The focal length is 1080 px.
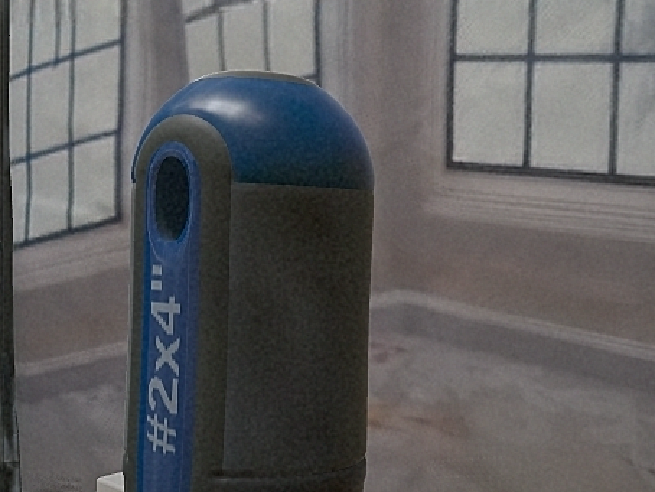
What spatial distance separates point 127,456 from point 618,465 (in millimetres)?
547

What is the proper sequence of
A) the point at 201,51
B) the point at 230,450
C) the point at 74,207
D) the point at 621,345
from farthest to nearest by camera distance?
1. the point at 74,207
2. the point at 201,51
3. the point at 621,345
4. the point at 230,450

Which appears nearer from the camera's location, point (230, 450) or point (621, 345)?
point (230, 450)

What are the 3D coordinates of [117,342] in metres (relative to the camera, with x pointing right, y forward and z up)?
(-0.187, 0.952, -0.086)

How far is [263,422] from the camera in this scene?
0.437 feet

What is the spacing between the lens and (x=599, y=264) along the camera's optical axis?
0.631m

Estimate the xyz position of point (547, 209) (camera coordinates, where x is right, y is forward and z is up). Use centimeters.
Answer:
(13.1, 64.7, 2.2)

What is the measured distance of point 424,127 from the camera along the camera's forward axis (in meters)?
0.704

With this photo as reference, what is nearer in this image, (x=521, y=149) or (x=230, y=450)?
(x=230, y=450)

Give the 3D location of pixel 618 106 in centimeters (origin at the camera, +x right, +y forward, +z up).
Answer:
(16.4, 61.3, 7.9)

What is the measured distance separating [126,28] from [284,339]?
813 millimetres

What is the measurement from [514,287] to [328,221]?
1.806 feet

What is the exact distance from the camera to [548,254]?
0.652 m

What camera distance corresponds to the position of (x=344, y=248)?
0.453ft

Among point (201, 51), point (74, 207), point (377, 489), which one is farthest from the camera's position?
point (74, 207)

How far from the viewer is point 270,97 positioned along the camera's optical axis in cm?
13.7

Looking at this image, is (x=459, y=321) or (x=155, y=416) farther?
(x=459, y=321)

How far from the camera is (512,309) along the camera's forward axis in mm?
677

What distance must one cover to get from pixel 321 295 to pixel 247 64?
0.689 meters

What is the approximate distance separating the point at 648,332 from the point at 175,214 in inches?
20.40

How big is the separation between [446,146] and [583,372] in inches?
6.46

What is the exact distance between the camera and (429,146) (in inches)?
27.67

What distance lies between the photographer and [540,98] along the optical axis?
0.645 m
